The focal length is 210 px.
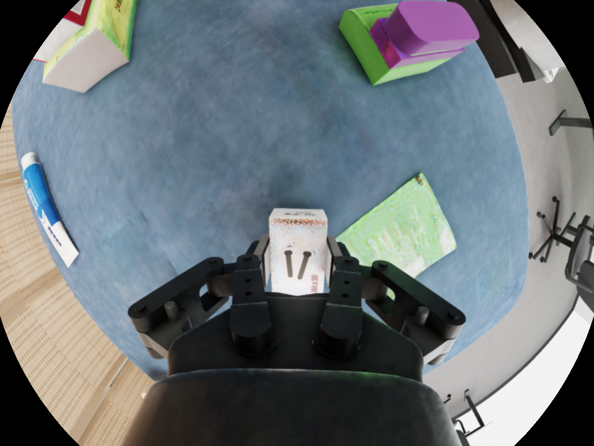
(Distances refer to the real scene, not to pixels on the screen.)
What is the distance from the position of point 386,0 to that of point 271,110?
6.67 inches

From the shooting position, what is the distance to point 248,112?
15.3cm

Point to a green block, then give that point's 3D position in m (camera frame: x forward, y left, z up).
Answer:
[376,69], at (0.123, -0.059, 0.114)

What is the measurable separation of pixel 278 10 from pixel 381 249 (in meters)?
0.24

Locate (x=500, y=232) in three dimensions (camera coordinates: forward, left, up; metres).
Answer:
(0.182, -0.255, -0.012)

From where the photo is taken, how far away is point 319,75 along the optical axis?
0.14 meters

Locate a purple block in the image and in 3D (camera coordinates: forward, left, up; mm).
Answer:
(443,29), at (63, -81, 108)

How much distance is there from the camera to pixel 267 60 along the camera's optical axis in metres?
0.14

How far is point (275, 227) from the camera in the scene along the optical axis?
13.3cm

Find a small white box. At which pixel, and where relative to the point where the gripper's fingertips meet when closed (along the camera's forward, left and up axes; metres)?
(293, 236), offset (-0.018, 0.003, 0.011)

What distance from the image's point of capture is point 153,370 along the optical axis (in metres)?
0.27

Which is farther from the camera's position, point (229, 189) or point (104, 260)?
point (104, 260)

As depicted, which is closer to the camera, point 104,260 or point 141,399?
point 104,260

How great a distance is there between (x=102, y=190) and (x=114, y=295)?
15.1cm

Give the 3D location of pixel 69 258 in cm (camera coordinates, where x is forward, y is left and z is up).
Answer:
(18.8, 34.3, -5.3)

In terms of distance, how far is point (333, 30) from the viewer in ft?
0.42

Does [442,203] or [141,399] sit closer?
[442,203]

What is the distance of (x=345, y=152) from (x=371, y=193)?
0.04m

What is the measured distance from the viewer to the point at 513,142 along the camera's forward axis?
0.15m

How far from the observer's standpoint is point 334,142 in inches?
6.31
